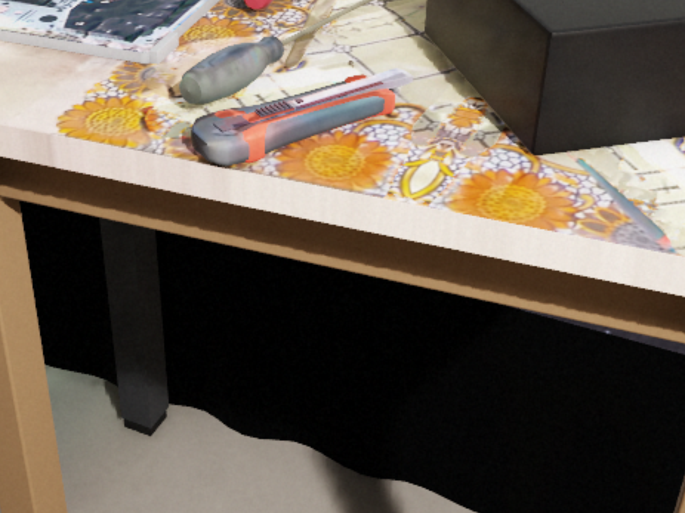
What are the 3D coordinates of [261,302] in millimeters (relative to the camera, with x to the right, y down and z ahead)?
(-120, 67, 1576)

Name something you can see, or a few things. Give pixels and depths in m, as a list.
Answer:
- utility knife (329, 102): 0.695 m
- black box (656, 71): 0.670 m
- long screwdriver (231, 61): 0.720 m

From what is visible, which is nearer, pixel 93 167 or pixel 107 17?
pixel 93 167

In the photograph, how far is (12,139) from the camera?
70.4 centimetres

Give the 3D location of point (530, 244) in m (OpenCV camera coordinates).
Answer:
(0.107, -0.007, 0.625)

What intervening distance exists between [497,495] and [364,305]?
35.0 centimetres

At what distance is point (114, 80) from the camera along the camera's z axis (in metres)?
0.758

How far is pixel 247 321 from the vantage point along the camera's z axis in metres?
1.605

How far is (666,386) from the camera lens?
1.378 metres

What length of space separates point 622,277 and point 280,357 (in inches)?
41.26

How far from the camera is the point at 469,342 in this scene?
1466 mm

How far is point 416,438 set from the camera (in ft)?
5.278

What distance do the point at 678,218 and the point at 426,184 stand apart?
0.145 metres

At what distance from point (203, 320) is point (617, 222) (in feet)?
3.605

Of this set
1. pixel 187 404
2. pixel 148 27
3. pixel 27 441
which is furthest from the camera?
pixel 187 404

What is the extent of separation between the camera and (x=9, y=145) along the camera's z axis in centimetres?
70.8

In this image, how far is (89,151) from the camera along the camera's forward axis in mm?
689

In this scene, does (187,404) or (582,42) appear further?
(187,404)
